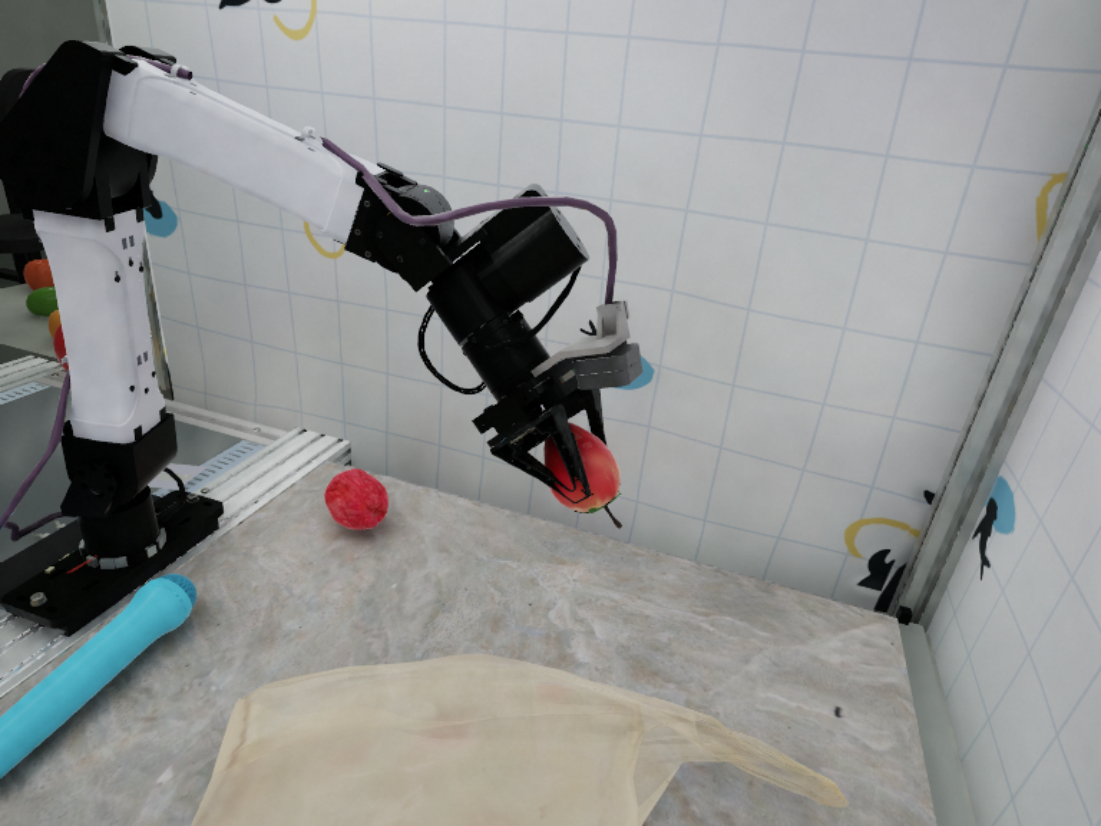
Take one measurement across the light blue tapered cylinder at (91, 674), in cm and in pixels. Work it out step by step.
Physical size: about 3.5 cm
Endpoints: (74, 654), (103, 687)
Apparent size = sqrt((103 - 74)^2 + (687 - 654)^2) = 44 px
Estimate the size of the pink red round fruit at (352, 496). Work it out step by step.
Physical size: about 7.1 cm
Endpoints: (333, 477), (379, 523)
Apparent size = sqrt((379 - 333)^2 + (523 - 477)^2) = 65 px
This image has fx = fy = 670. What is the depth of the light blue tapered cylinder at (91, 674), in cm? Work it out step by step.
Distance = focal length * physical size / apparent size = 670 * 3.5 / 44 = 53.3 cm
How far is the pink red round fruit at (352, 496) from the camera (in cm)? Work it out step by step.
Distance = focal length * physical size / apparent size = 670 * 7.1 / 65 = 73.2 cm
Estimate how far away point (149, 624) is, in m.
0.56
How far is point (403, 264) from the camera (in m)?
0.49
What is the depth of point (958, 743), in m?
0.59
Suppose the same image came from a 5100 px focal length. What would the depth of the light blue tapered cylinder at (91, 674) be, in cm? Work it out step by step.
Distance = focal length * physical size / apparent size = 5100 * 3.5 / 44 = 405.7 cm
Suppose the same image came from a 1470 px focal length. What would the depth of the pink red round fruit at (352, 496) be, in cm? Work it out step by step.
Distance = focal length * physical size / apparent size = 1470 * 7.1 / 65 = 160.6 cm
